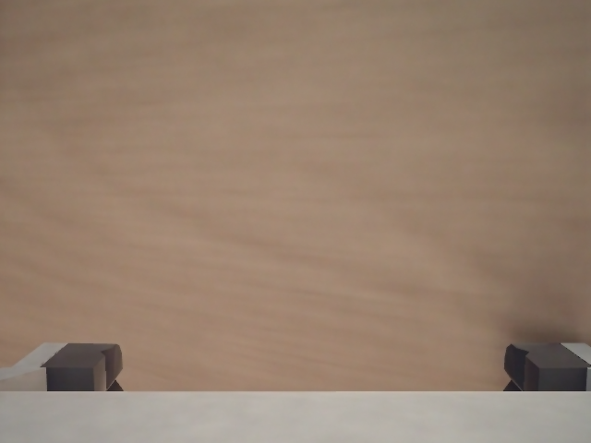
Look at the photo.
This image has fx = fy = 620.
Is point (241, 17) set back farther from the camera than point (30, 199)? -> Nope.
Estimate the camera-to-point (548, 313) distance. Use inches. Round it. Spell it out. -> Five inches.
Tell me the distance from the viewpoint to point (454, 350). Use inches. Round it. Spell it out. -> Six inches.
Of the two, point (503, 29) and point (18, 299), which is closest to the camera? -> Point (503, 29).
